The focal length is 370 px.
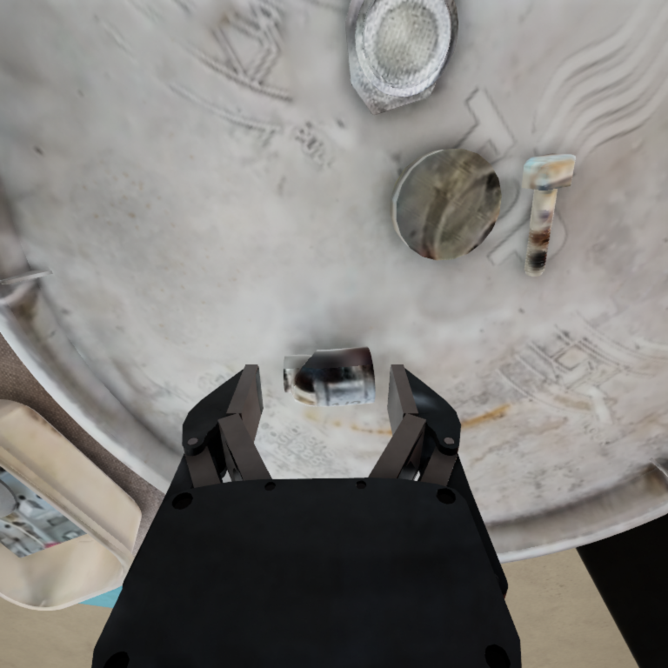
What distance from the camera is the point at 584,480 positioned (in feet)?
0.800

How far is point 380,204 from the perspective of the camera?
0.551 ft

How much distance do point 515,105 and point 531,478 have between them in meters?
0.218

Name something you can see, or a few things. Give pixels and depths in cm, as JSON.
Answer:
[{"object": "round cap", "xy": [450, 224], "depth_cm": 15.4}, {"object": "silver metal cylinder", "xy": [339, 375], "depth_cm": 18.1}]

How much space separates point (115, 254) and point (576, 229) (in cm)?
21.8

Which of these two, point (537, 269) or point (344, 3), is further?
point (537, 269)

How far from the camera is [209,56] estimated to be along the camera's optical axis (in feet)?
0.455

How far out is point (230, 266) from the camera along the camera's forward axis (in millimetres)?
183

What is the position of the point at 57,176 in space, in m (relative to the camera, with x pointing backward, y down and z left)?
(-0.160, -0.068, 0.119)

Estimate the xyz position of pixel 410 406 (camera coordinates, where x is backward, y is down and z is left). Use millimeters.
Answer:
(-150, 29, -31)

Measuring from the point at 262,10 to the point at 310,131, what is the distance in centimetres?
4.1

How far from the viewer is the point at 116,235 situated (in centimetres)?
17.4

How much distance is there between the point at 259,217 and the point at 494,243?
0.111 metres

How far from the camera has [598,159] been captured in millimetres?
158

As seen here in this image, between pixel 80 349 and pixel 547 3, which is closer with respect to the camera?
pixel 547 3

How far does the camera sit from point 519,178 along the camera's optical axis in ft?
0.533

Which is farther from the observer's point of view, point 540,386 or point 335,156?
point 540,386

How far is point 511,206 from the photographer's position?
16.8 cm
